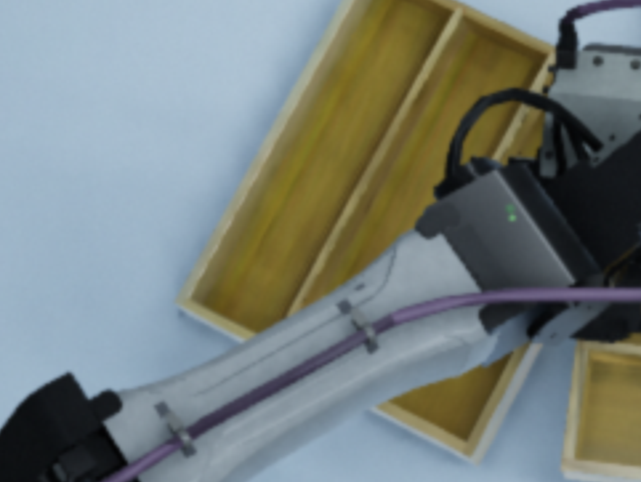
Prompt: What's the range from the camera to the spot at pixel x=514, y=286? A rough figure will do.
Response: roughly 107 cm

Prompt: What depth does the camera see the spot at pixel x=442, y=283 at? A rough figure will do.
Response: roughly 106 cm

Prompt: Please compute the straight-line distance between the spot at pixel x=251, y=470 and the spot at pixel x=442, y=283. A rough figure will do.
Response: roughly 12 cm

